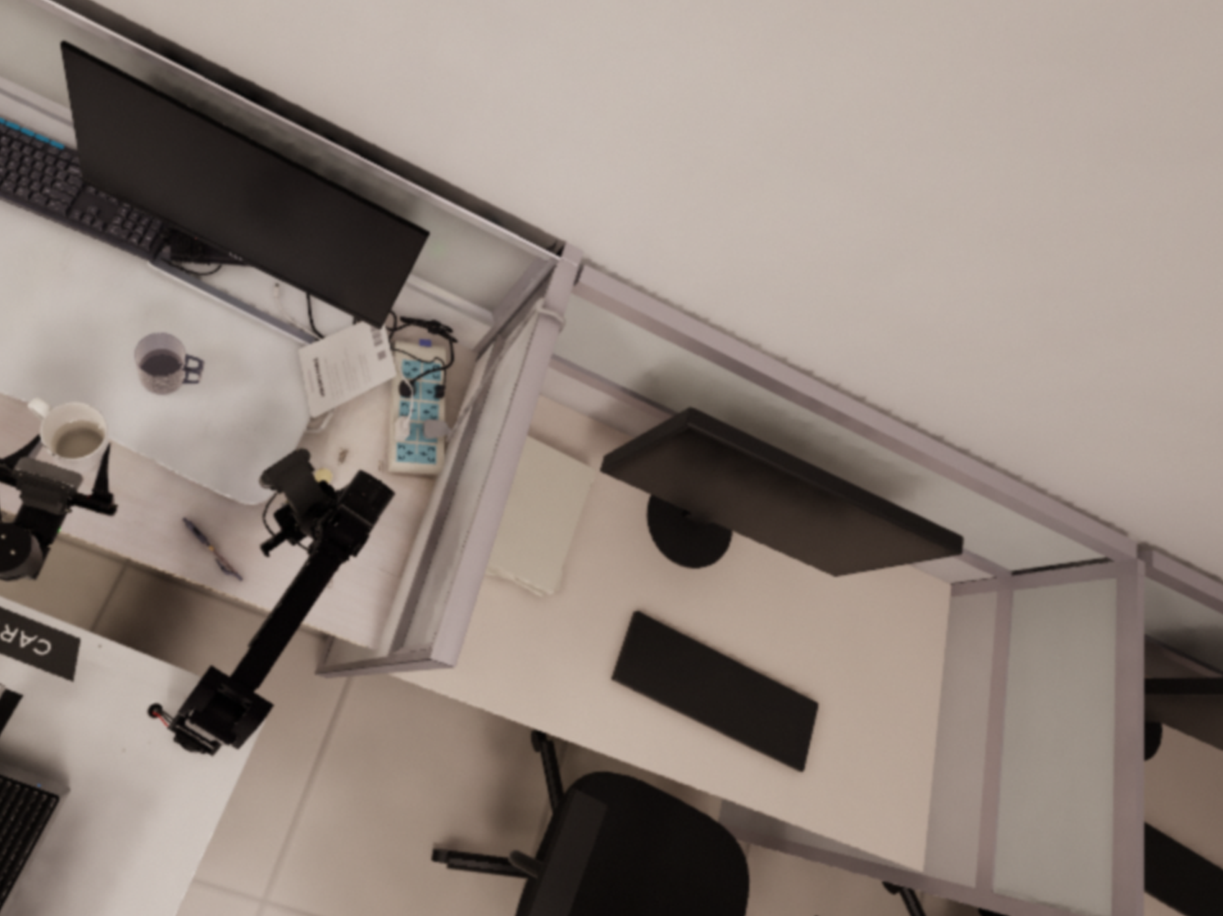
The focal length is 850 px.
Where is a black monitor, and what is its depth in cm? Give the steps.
Position in the image: (309, 240)
Edge pixels: (70, 109), (404, 284)
Apparent span = √((404 - 70)² + (284 - 109)²) = 377 px
Physical span ≈ 54.5 cm
Depth = focal length × physical span / apparent span = 850 × 54.5 / 377 = 122.9 cm
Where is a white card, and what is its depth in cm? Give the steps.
Position in the image: (331, 382)
Edge pixels: (332, 334), (358, 394)
Apparent span = √((358 - 332)² + (394 - 334)²) = 65 px
Physical span ≈ 11.9 cm
Depth = focal length × physical span / apparent span = 850 × 11.9 / 65 = 155.6 cm
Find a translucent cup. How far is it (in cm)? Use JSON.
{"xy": [166, 366], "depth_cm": 141.1}
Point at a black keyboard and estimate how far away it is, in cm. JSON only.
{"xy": [48, 172], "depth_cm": 144.6}
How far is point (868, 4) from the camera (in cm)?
84.8
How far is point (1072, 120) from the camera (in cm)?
89.1
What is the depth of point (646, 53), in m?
0.983
